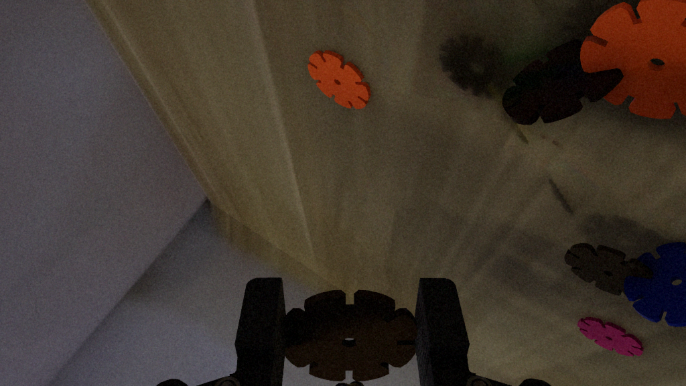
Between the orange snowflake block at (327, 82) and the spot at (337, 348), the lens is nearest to the spot at (337, 348).
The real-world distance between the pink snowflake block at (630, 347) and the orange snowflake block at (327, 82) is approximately 0.206 m.
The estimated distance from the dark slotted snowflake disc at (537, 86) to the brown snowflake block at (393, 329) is 0.074 m.
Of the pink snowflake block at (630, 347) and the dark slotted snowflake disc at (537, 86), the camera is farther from the pink snowflake block.
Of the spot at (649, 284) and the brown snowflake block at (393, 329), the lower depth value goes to the brown snowflake block at (393, 329).
